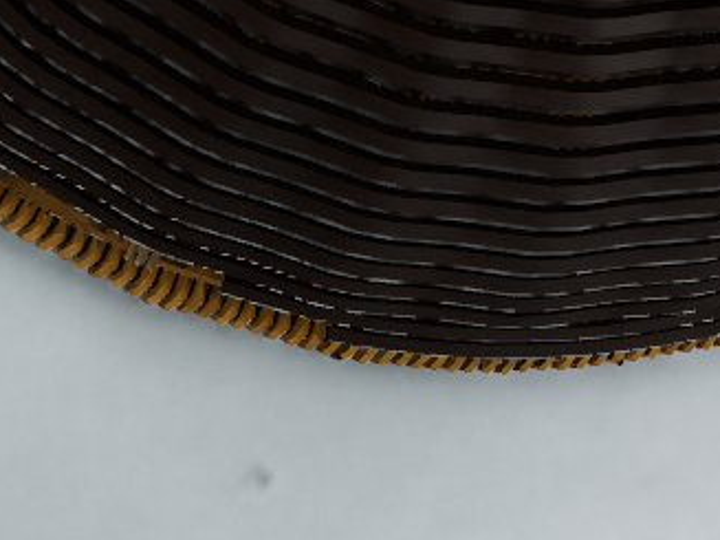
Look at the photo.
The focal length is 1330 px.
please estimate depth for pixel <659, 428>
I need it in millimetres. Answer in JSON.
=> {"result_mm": 227}
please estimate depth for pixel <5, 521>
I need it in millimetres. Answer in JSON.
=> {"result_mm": 224}
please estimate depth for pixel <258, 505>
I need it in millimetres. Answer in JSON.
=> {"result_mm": 225}
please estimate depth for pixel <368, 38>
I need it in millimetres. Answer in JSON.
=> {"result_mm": 165}
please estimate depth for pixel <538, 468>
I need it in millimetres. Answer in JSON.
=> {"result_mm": 227}
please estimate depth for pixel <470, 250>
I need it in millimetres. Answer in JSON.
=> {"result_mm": 192}
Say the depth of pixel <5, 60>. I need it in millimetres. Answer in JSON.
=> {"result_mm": 179}
